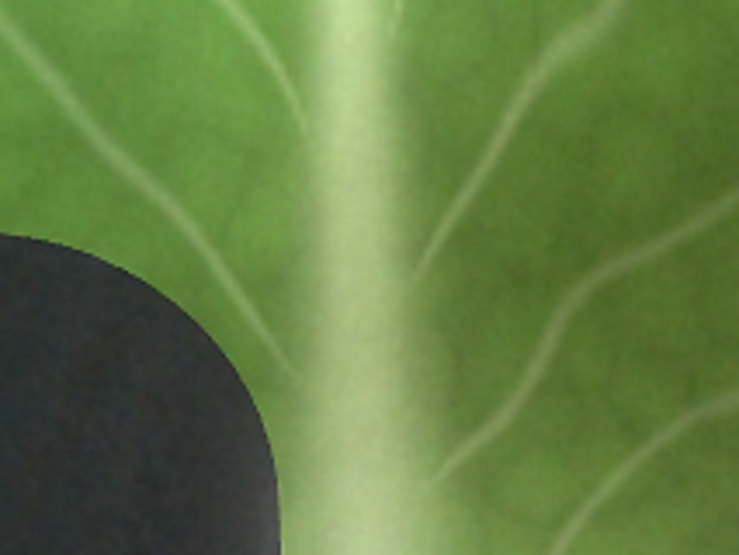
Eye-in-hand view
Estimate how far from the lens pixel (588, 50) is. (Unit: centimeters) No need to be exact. Estimated at 15 centimeters.
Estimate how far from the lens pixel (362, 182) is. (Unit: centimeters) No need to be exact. Estimated at 16 centimeters.
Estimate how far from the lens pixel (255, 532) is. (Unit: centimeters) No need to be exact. Estimated at 5 centimeters.
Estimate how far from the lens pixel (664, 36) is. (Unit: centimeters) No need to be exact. Estimated at 15 centimeters.
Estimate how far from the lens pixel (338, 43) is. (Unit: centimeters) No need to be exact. Estimated at 16 centimeters.
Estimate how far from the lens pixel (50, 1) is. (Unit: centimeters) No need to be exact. Estimated at 15 centimeters.
